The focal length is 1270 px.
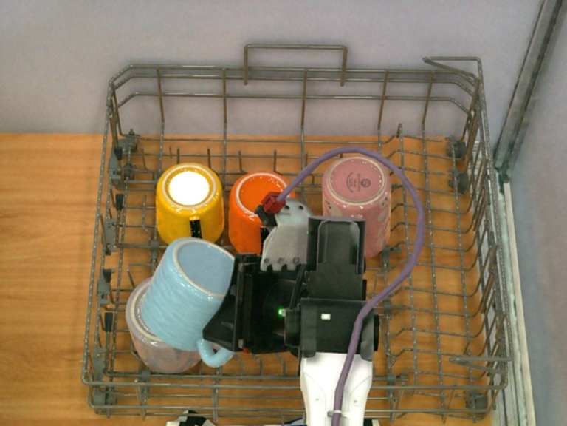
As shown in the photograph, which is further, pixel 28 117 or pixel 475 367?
pixel 28 117

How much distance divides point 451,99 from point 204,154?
1.137ft

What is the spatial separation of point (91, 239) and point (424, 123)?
1.629 ft

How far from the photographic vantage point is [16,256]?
170.4 cm

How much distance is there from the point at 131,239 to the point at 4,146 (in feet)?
0.78

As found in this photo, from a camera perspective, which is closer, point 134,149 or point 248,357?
point 248,357

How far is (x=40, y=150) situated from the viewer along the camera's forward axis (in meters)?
1.79

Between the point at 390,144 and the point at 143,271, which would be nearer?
the point at 143,271

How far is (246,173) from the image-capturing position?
170.1 centimetres

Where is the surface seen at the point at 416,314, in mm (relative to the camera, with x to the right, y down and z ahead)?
(175, 134, 1675)

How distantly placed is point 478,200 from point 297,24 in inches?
12.68

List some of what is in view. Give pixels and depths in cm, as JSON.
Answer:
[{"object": "light blue cup", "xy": [184, 274], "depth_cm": 135.1}, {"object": "yellow cup", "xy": [179, 194], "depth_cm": 161.2}, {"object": "grey wire dish rack", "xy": [480, 406], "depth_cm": 157.6}]

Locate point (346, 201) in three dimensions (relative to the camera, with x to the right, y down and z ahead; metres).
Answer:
(0.078, -0.014, 1.569)

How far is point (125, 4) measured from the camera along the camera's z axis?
62.15 inches

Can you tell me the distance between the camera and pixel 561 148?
1.55 meters

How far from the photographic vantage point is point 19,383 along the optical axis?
161.2 centimetres

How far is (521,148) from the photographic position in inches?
70.30

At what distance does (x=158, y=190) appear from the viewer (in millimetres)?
1613
